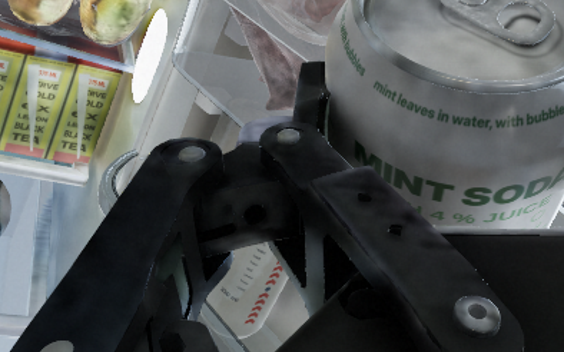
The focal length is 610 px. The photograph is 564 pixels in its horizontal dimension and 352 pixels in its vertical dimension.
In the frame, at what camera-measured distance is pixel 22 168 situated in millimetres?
769

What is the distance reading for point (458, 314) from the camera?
0.240 ft

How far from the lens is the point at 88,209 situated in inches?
31.59

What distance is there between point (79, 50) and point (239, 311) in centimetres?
37.0

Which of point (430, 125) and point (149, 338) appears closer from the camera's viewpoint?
point (149, 338)

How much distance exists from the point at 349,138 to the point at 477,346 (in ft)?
0.233

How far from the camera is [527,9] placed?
4.90 inches

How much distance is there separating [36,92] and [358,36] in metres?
0.705

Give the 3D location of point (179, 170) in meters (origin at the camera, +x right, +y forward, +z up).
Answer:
(-0.018, 0.112, 0.001)

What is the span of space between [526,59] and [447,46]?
16 mm

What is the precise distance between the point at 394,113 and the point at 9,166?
73.2cm

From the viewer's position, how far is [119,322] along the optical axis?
0.270 feet

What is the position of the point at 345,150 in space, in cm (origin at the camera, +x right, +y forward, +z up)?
(1.5, 14.1, 0.6)

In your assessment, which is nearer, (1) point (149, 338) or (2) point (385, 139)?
(1) point (149, 338)

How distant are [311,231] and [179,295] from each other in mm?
25

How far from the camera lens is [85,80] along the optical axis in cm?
76.1

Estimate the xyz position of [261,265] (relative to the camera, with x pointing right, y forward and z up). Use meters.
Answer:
(-0.014, 0.448, -0.064)

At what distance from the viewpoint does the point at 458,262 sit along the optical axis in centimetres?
8.2

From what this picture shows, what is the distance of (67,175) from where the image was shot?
792 millimetres

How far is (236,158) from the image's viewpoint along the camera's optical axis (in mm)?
124
